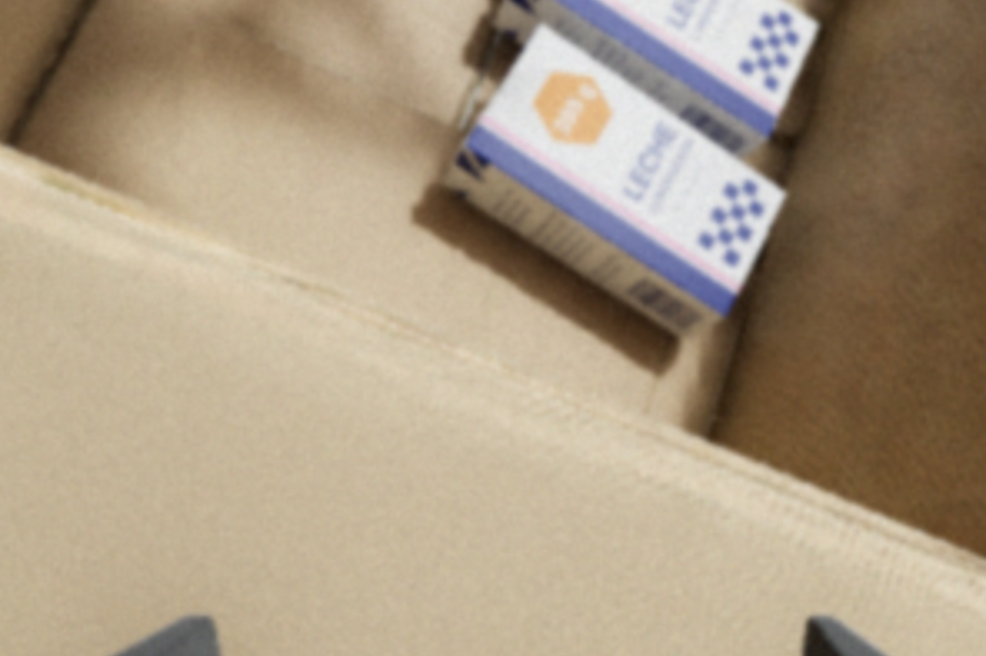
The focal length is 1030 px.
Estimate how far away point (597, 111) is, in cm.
38.8
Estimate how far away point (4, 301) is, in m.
0.15
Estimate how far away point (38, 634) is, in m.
0.15
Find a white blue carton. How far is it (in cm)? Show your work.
Location: (561, 128)
Opposite edges: (490, 102), (749, 270)
Apparent size = √((749 - 490)² + (270 - 102)²) = 309 px
Actual size ≈ 11.6 cm
Distance from the camera = focal length × actual size / apparent size = 1030 × 11.6 / 309 = 38.7 cm
